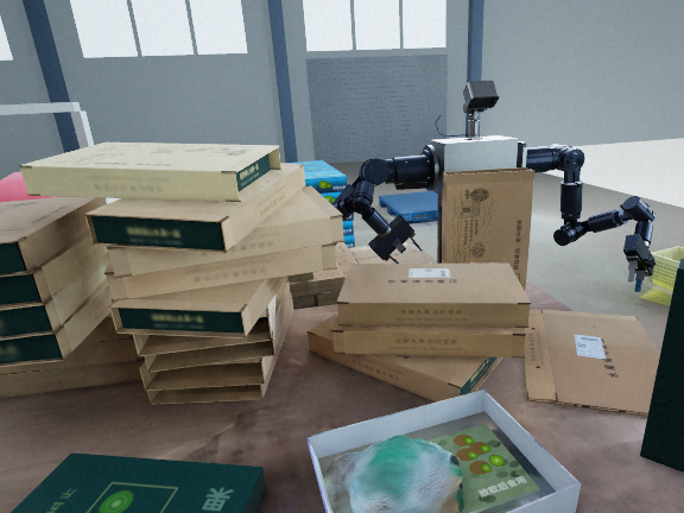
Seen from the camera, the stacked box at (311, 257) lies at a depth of 1129 mm.
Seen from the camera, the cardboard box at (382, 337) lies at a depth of 1225 mm.
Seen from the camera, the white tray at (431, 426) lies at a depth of 1054 mm.
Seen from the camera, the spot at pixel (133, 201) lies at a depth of 1040 mm.
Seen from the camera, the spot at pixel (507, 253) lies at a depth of 1600 mm.
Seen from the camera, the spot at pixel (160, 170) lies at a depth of 1018 mm.
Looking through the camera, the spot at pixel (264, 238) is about 1072 mm away.
